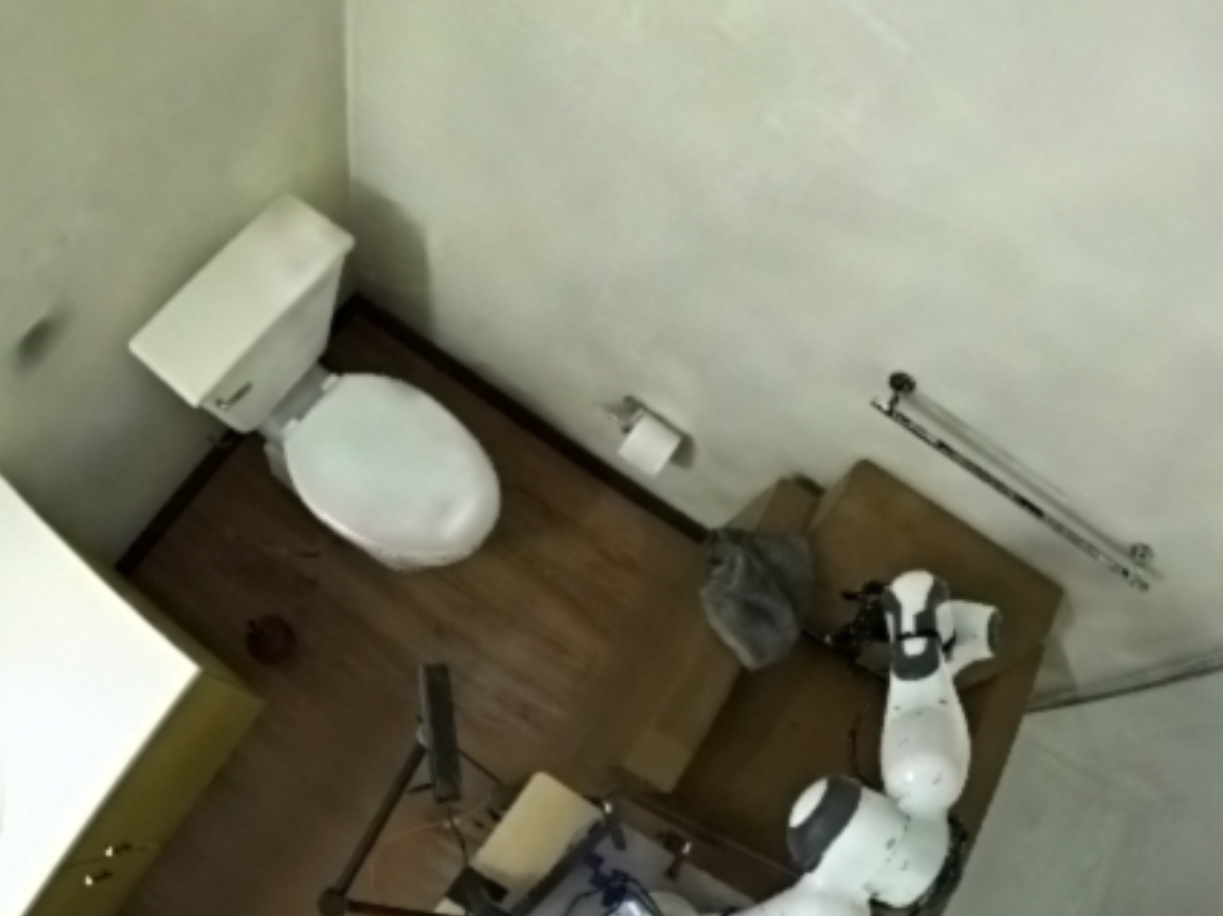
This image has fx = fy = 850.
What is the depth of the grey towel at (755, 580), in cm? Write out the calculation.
Actual size ≈ 26.9 cm
Edges: (748, 668), (760, 534)
Size in pixels = √((760 − 748)² + (668 − 534)²) = 135 px
Depth = focal length × actual size / size in pixels = 850 × 26.9 / 135 = 169.4 cm
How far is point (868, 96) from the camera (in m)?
1.076
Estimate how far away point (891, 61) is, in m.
1.018
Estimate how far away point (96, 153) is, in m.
1.089
